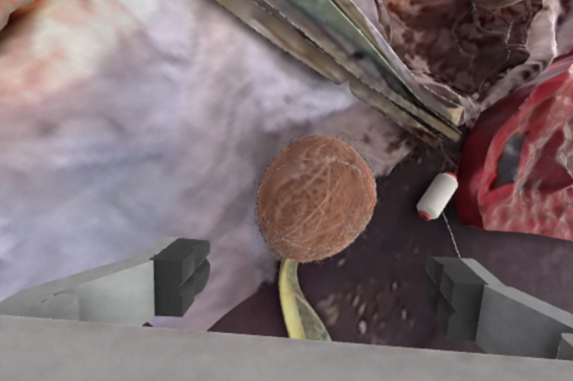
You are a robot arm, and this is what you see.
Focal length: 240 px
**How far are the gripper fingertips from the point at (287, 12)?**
The Euclidean distance from the gripper fingertips to the point at (287, 12) is 17.4 centimetres.

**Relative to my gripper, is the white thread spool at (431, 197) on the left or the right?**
To grasp the white thread spool at (431, 197), the jaws have to slide right.

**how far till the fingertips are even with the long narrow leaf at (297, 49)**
Only counting the approach direction, the long narrow leaf at (297, 49) is forward of the fingertip plane by 11.9 centimetres.

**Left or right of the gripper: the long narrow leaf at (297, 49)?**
The long narrow leaf at (297, 49) lies to the gripper's left.

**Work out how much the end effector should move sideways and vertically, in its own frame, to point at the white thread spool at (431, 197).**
In the end effector's frame, pointing the fingers straight at the white thread spool at (431, 197) calls for a shift of 10.9 centimetres right and 1.8 centimetres down.

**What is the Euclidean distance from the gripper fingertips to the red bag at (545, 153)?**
Right now, the red bag is 32.9 centimetres from the gripper tips.

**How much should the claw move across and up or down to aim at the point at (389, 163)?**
The planar move that aligns the end effector with the point at (389, 163) is 6.4 centimetres right and 1.7 centimetres up.

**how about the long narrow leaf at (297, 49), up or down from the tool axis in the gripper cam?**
To line up on the long narrow leaf at (297, 49), the camera view shows the gripper should go up.

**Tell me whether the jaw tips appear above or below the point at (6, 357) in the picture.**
The jaw tips appear above the point at (6, 357) in the picture.

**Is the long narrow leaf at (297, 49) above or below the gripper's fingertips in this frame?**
In the frame, the long narrow leaf at (297, 49) is above the gripper's fingertips.

